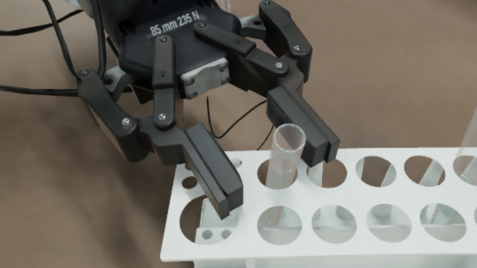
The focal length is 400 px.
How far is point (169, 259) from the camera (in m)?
0.198
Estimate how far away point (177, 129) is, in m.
0.216
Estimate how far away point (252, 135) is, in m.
0.389
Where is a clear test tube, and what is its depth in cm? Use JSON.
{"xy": [284, 139], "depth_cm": 19.7}
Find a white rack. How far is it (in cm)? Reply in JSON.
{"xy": [250, 256], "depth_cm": 19.8}
